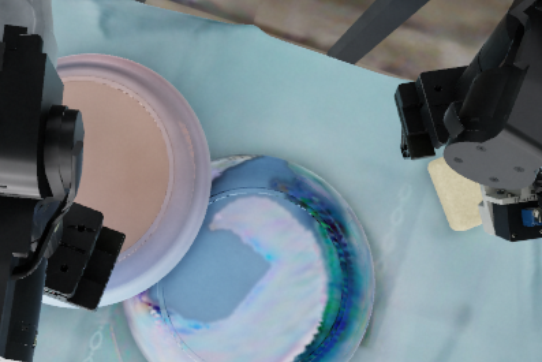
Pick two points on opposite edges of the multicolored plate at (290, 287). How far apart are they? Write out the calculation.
Actual size ≈ 19.3 cm
Opposite edges: (190, 246), (355, 350)
Apparent size = sqrt((355 - 190)^2 + (350 - 246)^2) = 195 px
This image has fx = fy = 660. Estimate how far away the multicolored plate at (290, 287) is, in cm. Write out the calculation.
Distance = focal length * actual size / apparent size = 660 * 19.3 / 195 = 65.3 cm
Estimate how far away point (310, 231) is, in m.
0.633
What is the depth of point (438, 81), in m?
0.533
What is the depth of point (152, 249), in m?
0.596
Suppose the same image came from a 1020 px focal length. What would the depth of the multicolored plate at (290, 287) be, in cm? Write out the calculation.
Distance = focal length * actual size / apparent size = 1020 * 19.3 / 195 = 101.0 cm
